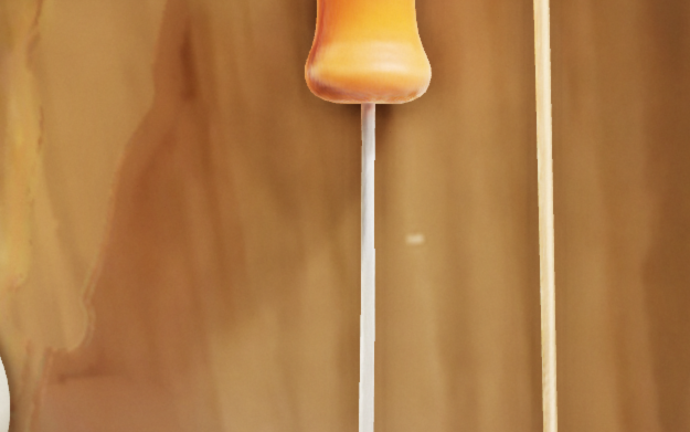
Between the spot at pixel column 121, row 195 and the orange screwdriver near column 365, row 67, what's closest to the camera? The orange screwdriver near column 365, row 67.
Estimate the true distance between the spot at pixel column 378, row 199 and the spot at pixel column 121, row 195. Around 5.2 centimeters.
What depth does the camera see the spot at pixel column 562, row 404 at? Around 13.9 centimeters.
Depth reading at the spot at pixel column 378, row 199? Around 14.0 centimeters.
What's the z-distance of the spot at pixel column 488, row 319 from the camera? Around 13.9 centimeters.
the depth at the spot at pixel column 604, row 422? Around 13.9 centimeters.
the depth at the spot at pixel column 55, row 262? Around 15.3 centimeters.
